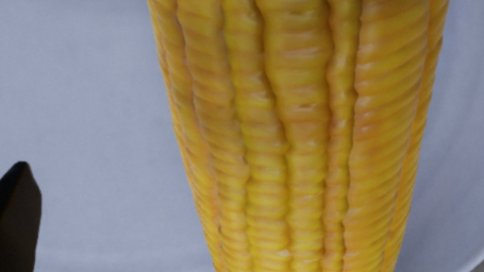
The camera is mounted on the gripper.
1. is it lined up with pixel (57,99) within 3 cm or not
No.
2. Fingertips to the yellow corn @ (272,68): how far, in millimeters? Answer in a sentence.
Measured from the fingertips, the yellow corn @ (272,68) is 19 mm away.
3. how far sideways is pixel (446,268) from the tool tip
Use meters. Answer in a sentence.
Measured sideways from the fingers, the position of pixel (446,268) is 0.038 m to the right.
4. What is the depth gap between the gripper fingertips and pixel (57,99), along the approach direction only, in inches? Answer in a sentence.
To be level with pixel (57,99), the gripper must still advance 2.2 in.
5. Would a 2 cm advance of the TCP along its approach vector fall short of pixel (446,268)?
Yes.
